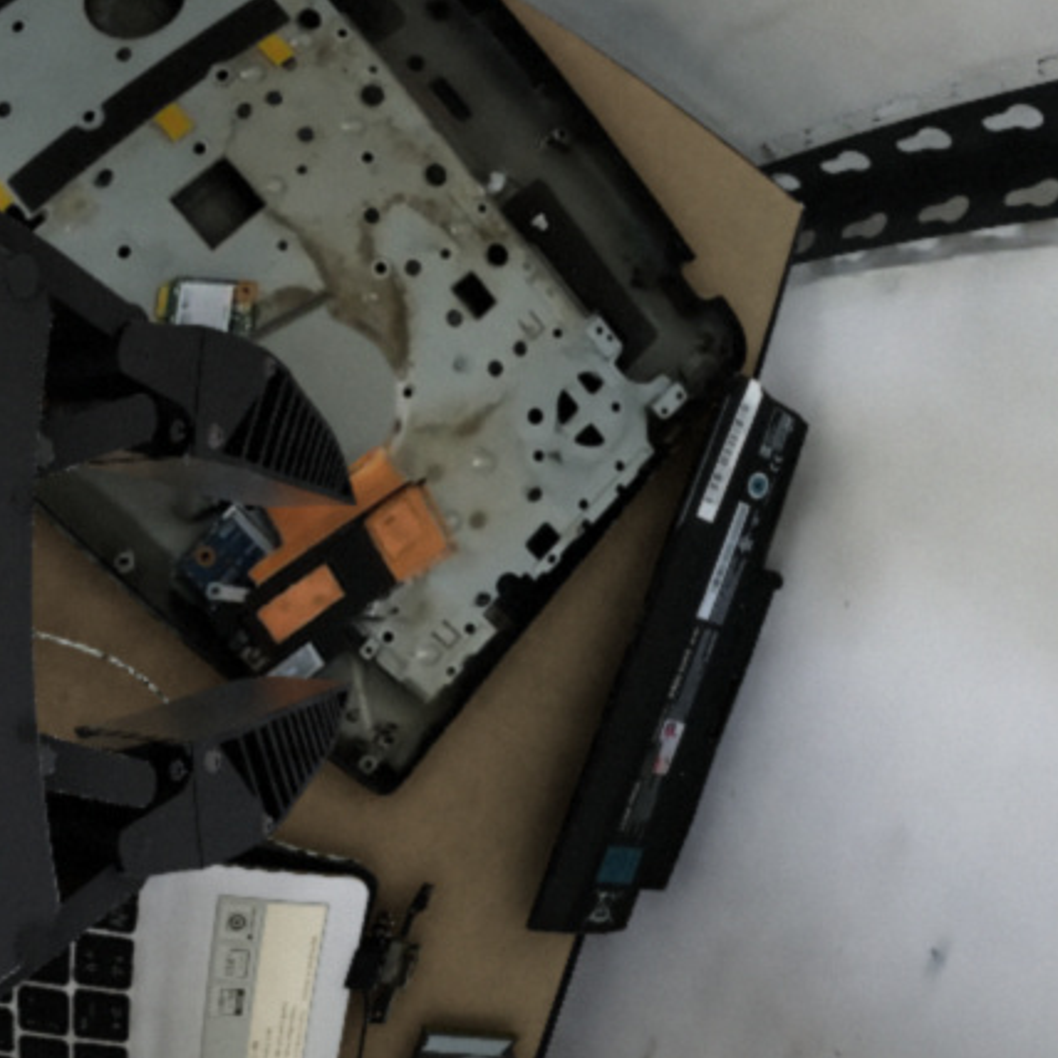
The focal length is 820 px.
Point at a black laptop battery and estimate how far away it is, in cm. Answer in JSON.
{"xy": [682, 709], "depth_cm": 28.7}
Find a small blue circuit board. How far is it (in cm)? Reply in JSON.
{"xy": [241, 553], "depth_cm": 20.6}
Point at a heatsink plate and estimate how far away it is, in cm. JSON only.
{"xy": [328, 563], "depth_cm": 21.7}
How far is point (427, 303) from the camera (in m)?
0.225
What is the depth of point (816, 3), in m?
0.266
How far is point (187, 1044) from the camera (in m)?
0.198
